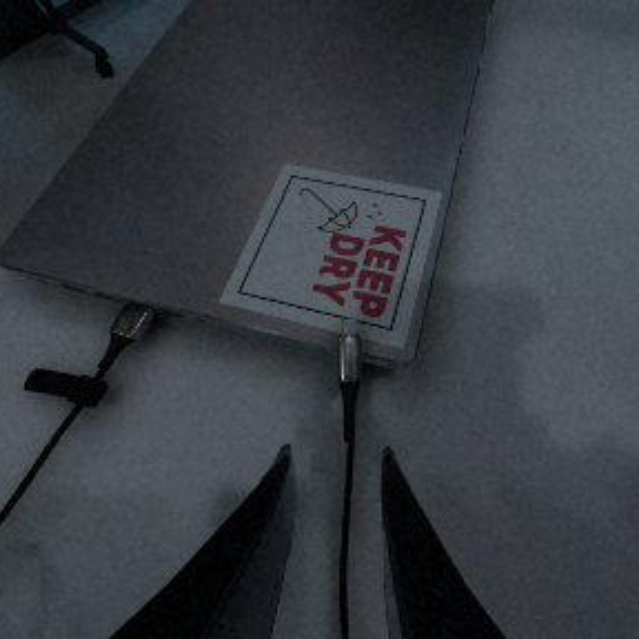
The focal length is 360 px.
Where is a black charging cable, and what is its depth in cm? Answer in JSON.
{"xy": [87, 389], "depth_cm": 16.4}
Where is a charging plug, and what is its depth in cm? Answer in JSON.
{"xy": [347, 349], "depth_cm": 14.9}
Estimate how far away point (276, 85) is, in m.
0.23
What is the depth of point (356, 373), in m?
0.15
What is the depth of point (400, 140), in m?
0.20
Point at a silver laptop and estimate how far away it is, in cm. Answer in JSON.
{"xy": [165, 207], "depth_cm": 19.4}
